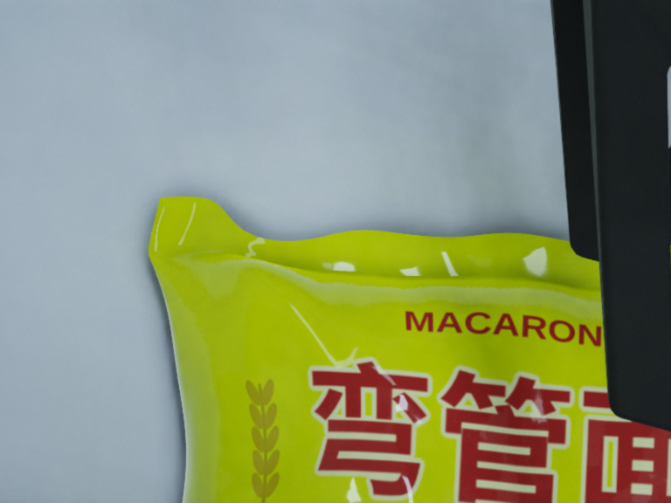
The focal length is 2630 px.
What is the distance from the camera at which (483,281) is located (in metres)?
0.528

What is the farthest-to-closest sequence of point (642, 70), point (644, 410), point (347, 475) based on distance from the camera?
point (347, 475)
point (644, 410)
point (642, 70)

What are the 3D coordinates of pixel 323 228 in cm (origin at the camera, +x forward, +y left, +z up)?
(55.3, 0.2, 0.5)

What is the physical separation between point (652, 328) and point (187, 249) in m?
0.173

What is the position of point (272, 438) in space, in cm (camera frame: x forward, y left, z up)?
(50.8, 1.2, -3.6)

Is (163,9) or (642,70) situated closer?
(642,70)

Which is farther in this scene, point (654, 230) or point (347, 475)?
point (347, 475)

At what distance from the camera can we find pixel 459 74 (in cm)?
56.1

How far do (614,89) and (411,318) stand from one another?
156 millimetres

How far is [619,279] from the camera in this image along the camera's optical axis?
0.381 m

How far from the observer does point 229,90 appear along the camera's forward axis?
559 millimetres

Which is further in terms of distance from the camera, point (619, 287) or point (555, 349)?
point (555, 349)

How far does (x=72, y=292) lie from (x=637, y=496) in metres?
0.128

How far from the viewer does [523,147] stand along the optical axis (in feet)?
1.829

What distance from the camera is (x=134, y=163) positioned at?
556 mm

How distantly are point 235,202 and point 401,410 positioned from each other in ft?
0.242

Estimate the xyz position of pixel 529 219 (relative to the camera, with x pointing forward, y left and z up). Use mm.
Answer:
(554, -41, 7)

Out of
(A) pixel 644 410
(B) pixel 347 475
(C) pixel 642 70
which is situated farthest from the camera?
(B) pixel 347 475

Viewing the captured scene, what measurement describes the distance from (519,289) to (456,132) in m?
0.048

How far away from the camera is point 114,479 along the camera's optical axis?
1.779 ft

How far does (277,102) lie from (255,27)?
0.057ft

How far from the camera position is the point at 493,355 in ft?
1.674

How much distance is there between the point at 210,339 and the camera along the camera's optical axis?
521 millimetres
